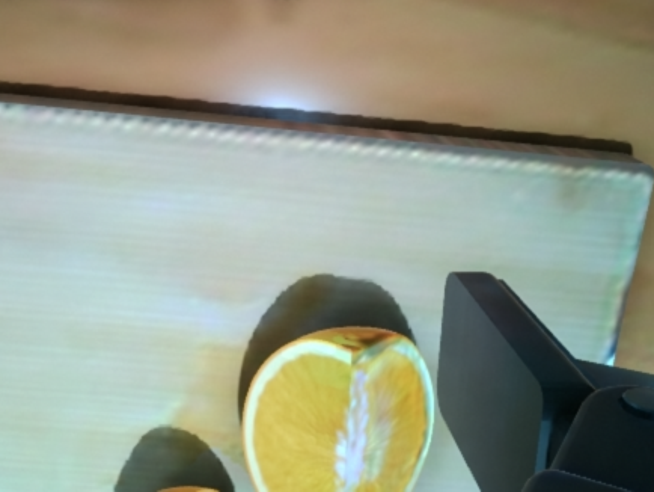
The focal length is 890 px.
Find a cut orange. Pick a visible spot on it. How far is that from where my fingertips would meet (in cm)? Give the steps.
Where the fingertips would meet: at (191, 317), depth ≈ 13.9 cm
Cut orange: at (365, 430), depth ≈ 27.2 cm
Ahead = object depth − fingertip depth = 27.2 − 13.9 = 13.3 cm
Right of the fingertips ≈ 5.2 cm
Down from the fingertips ≈ 4.9 cm
Total distance = √(ahead² + right² + down²) = √(13.3² + 5.2² + 4.9²) = 15.1 cm
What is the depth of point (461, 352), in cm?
12.0
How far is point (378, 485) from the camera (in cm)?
28.3
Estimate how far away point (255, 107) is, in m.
0.296
